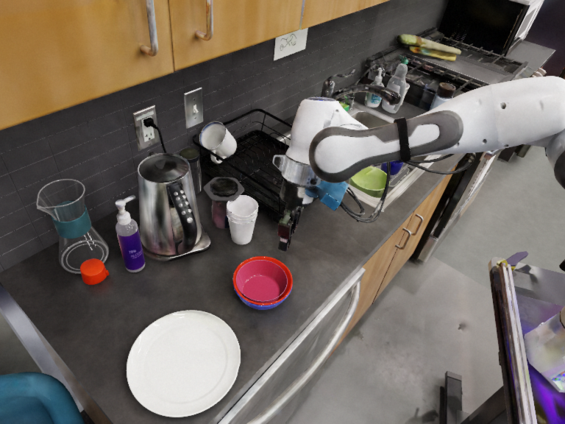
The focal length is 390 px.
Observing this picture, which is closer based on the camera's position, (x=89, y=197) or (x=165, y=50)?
(x=165, y=50)

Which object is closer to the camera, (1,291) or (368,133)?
(368,133)

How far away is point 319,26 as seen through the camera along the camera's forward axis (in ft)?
4.689

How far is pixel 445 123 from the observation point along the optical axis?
63.0 centimetres

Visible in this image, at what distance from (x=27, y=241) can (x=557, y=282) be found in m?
1.506

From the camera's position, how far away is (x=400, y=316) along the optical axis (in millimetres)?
1956

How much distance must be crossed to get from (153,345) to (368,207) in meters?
0.735

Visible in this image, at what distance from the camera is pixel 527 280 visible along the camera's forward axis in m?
1.232

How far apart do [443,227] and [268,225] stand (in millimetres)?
1215

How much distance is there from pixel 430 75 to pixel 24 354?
209.6cm

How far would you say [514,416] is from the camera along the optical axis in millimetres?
923

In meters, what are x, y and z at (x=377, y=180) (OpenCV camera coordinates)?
(0.354, -0.117, 1.478)

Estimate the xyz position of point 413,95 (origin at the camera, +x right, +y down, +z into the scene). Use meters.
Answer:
(0.583, -0.521, 1.760)

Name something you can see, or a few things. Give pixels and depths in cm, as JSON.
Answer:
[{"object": "pink bowl", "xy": [263, 274], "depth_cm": 97.5}, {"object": "long curved bar", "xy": [263, 402], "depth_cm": 93.7}, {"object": "white plate", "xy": [182, 354], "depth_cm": 81.6}, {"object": "small orange cap", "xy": [90, 273], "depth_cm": 90.2}, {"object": "purple pump bottle", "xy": [135, 260], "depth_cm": 92.9}, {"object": "faucet", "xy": [327, 92], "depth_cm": 144.6}]

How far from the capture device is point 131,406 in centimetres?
73.8

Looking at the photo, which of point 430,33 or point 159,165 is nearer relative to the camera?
point 159,165

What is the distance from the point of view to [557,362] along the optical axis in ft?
2.995

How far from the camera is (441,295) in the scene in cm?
207.6
